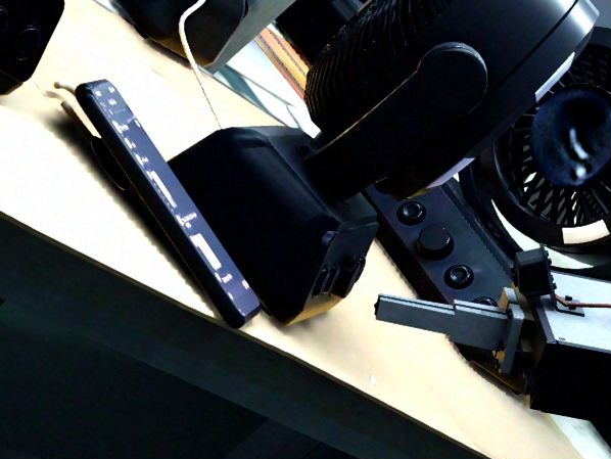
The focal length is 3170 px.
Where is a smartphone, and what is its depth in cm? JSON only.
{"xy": [118, 121], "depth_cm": 180.4}
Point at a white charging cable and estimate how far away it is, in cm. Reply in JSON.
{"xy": [198, 78], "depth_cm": 220.5}
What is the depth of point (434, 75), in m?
1.87
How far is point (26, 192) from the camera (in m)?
1.63
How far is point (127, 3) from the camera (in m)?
2.24
